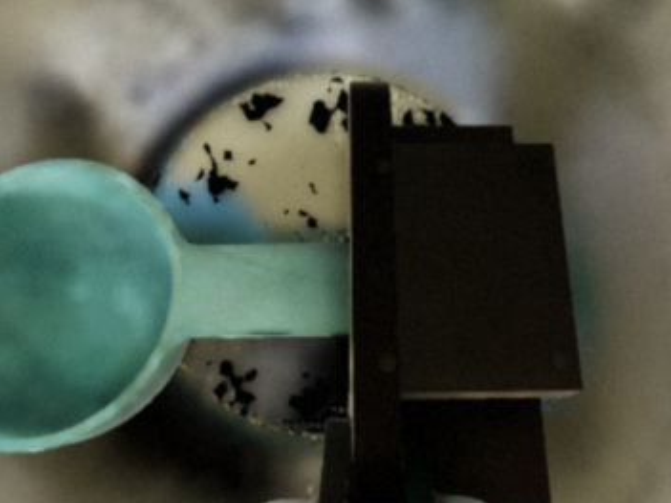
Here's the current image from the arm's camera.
distance camera to the surface at (591, 111) (millimeters) = 227
more distant: the surface at (239, 278) or the surface at (605, 159) = surface at (605, 159)
measured depth of the surface at (389, 266) (millimeters) = 154
more remote of the surface at (88, 142) and the surface at (373, 310) = surface at (88, 142)
true distance the surface at (239, 278) to the surface at (234, 16) (millimeters) = 105
depth to the surface at (234, 16) (millimeters) = 239
